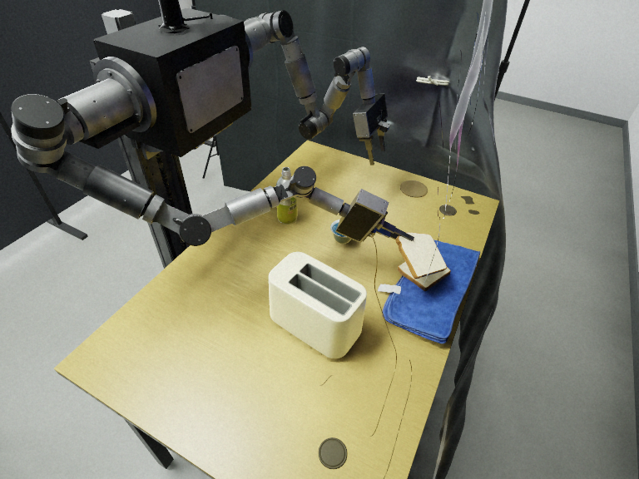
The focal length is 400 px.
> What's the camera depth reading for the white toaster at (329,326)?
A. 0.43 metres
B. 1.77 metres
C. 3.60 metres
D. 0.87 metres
D
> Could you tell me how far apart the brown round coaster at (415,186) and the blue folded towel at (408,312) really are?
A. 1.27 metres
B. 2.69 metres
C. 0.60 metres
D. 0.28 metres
C
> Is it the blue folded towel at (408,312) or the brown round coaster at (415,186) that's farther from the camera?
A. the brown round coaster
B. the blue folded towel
A
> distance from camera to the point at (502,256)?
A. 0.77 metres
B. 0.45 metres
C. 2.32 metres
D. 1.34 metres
D
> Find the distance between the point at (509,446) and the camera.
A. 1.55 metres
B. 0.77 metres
A
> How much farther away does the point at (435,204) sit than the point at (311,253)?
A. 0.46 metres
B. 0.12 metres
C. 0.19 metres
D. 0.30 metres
C
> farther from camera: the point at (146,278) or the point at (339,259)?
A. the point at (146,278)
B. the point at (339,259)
A
